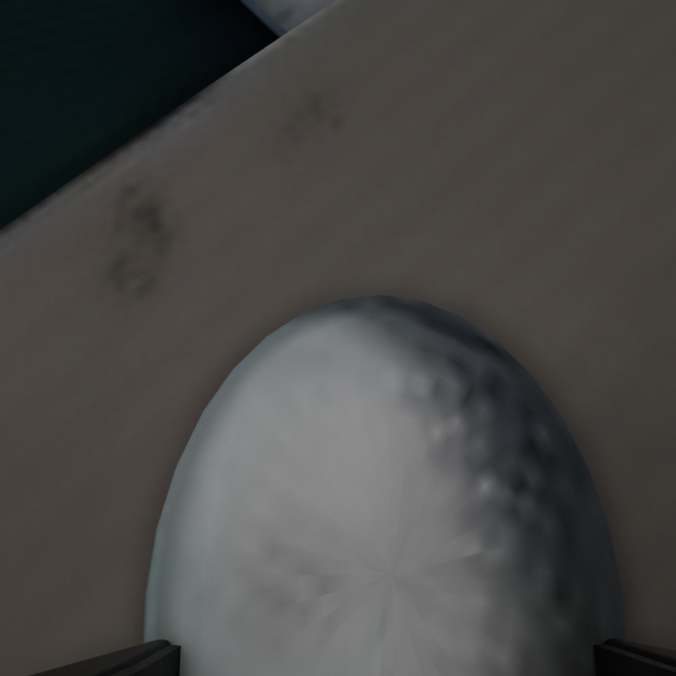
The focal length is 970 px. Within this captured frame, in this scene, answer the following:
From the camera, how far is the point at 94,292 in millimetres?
130

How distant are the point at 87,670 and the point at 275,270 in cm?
7.6

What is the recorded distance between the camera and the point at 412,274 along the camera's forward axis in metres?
0.13

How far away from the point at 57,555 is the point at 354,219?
0.192ft

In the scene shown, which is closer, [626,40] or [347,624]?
[347,624]

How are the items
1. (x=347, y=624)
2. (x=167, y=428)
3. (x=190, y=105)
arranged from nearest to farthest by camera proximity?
1. (x=347, y=624)
2. (x=167, y=428)
3. (x=190, y=105)

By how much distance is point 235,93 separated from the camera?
0.478 feet

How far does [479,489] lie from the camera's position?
0.290 feet

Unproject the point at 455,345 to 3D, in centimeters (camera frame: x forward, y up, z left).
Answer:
(9.8, -0.1, -1.2)

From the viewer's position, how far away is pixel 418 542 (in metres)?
0.09

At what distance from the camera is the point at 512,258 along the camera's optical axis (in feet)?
0.43

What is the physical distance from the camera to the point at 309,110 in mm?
144

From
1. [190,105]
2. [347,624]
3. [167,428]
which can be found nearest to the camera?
[347,624]

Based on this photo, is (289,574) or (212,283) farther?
(212,283)

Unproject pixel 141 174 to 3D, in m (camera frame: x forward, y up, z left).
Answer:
(0.139, 0.023, 0.028)

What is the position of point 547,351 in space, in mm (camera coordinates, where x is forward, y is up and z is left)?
(124, -2, -27)

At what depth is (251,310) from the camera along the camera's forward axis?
0.13 m

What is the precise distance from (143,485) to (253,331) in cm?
2.4

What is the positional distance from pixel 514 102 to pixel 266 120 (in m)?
0.04

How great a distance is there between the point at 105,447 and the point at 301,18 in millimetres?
78

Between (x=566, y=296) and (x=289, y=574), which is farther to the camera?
(x=566, y=296)

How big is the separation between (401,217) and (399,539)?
6.0 centimetres

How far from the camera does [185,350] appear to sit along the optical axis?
126 mm
